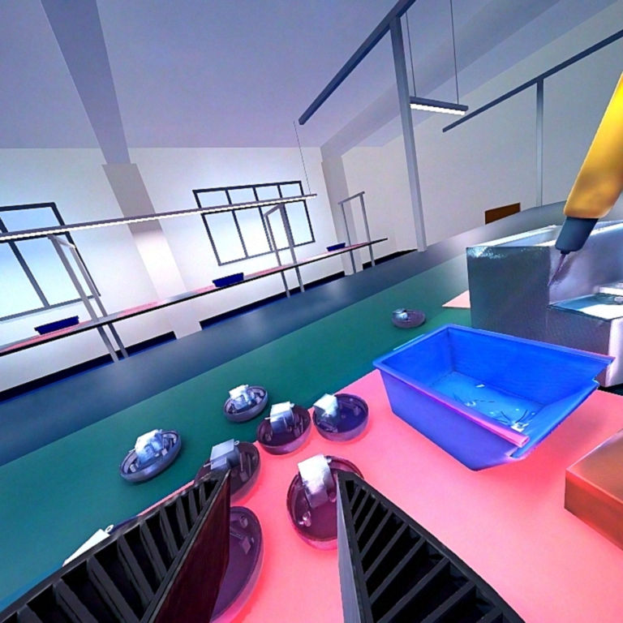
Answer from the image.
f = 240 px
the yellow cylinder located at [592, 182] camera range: 0.19 metres
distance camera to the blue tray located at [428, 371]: 0.29 metres
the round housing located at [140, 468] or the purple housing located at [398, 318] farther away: the purple housing
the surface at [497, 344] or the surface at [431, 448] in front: the surface at [431, 448]
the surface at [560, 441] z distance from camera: 0.19 metres
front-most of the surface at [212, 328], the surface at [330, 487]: the surface at [330, 487]
